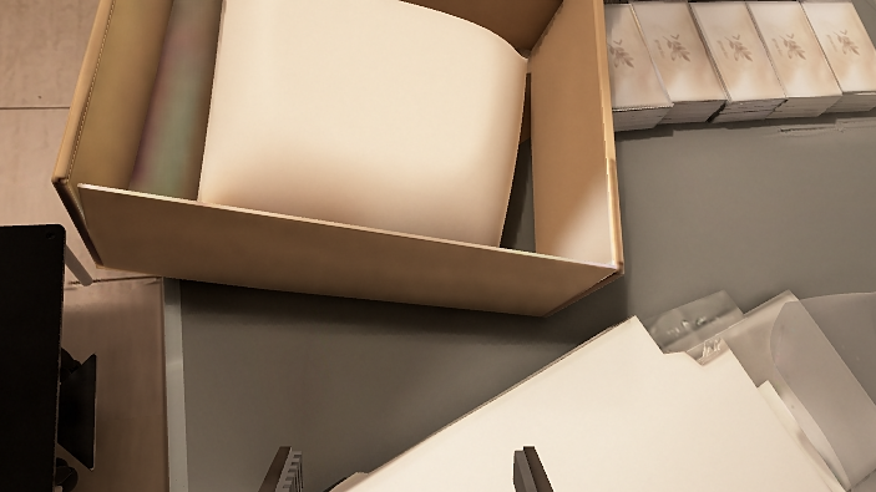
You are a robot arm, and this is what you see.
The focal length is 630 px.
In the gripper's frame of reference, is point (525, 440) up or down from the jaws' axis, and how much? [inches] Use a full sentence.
For the arm to point straight at point (525, 440), its up/down shift in the gripper frame is 2.2 in down.
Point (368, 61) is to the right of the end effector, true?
No
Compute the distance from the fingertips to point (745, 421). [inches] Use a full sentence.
Point (745, 421) lies roughly 9.6 in from the fingertips.
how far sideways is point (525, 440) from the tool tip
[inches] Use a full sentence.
The left/right gap between the gripper fingers and point (525, 440) measures 2.3 in to the right.
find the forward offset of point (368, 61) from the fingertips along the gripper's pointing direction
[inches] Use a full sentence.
The along-axis distance from the fingertips to point (368, 61) works out to 7.6 in.
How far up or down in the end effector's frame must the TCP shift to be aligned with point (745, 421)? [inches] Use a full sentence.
In the gripper frame, the vertical correction needed to align with point (745, 421) is 2.3 in down.
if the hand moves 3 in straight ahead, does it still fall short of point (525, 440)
Yes
